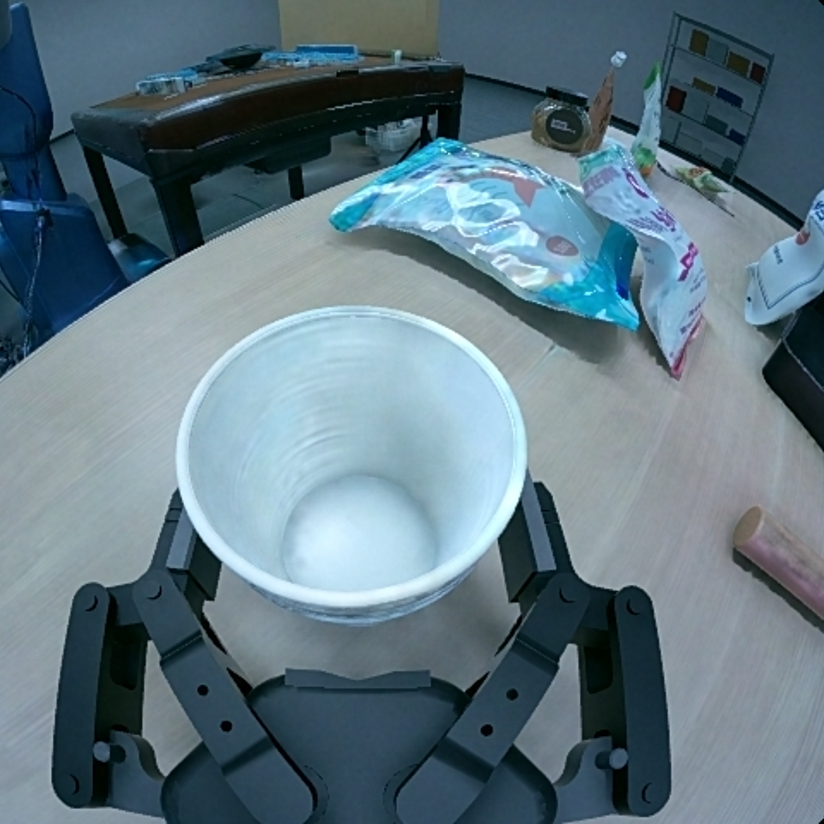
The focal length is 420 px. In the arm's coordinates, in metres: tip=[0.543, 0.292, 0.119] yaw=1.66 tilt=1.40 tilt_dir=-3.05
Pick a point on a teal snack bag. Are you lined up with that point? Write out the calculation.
Teal snack bag: at (563, 253)
Spot straight below the gripper: (363, 505)
Gap right in the image ≈ 0.127 m
Gap up in the image ≈ 0.158 m
Image right, in the arm's axes = (cos(yaw), sin(yaw)) = (cos(1.66), sin(1.66)) = (-0.089, 0.996)
Image up, in the arm's axes = (-sin(yaw), cos(yaw)) = (-0.996, -0.089)
Move = gap right × image right + gap up × image up = 0.127 × (-0.089, 0.996) + 0.158 × (-0.996, -0.089) = (-0.169, 0.112) m
Goal = tip + move = (0.543, 0.292) + (-0.169, 0.112) = (0.374, 0.404) m
Distance to move = √((-0.169)² + 0.112²) = 0.203 m
Lined up (within 0.02 m)? 0.203 ≥ 0.02, so no
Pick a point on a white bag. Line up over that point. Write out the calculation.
White bag: at (793, 285)
Spot straight below the gripper: (363, 505)
Gap right in the image ≈ 0.374 m
Gap up in the image ≈ 0.155 m
Image right, in the arm's axes = (cos(yaw), sin(yaw)) = (cos(1.66), sin(1.66)) = (-0.089, 0.996)
Image up, in the arm's axes = (-sin(yaw), cos(yaw)) = (-0.996, -0.089)
Move = gap right × image right + gap up × image up = 0.374 × (-0.089, 0.996) + 0.155 × (-0.996, -0.089) = (-0.188, 0.359) m
Goal = tip + move = (0.543, 0.292) + (-0.188, 0.359) = (0.355, 0.651) m
Distance to move = √((-0.188)² + 0.359²) = 0.405 m
Lined up before moving (within 0.02 m)? 0.405 ≥ 0.02, so no
